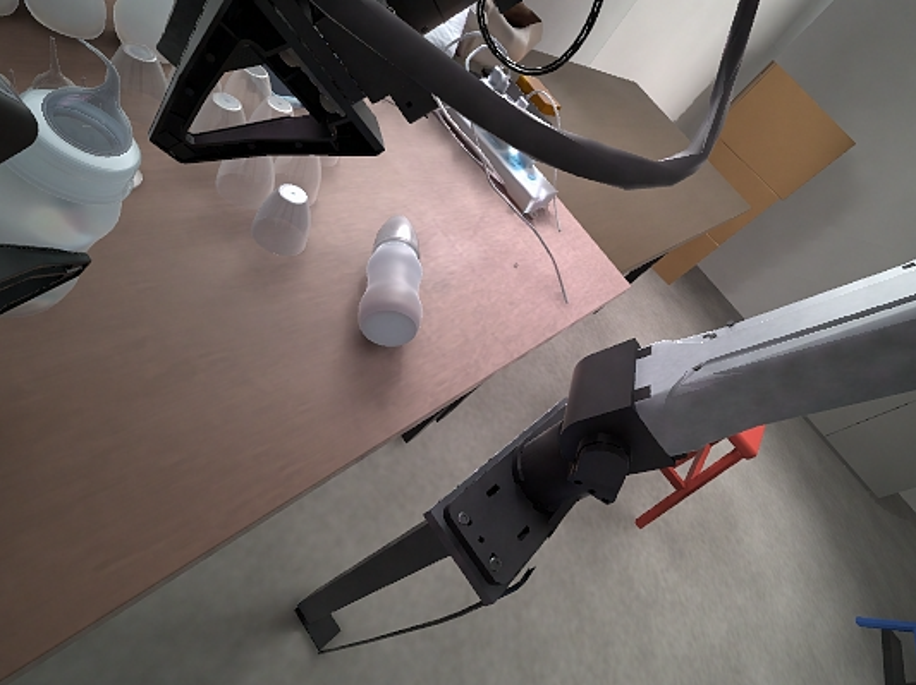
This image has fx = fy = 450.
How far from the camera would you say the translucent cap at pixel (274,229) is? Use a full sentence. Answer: From the viewpoint of this photo, the translucent cap at pixel (274,229) is 368mm away.
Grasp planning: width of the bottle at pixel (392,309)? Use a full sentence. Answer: A grasp on the bottle at pixel (392,309) requires a jaw opening of about 43mm.
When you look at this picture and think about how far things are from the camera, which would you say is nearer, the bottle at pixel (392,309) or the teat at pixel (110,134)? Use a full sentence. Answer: Looking at the bottle at pixel (392,309) and the teat at pixel (110,134), the camera sits closer to the teat.
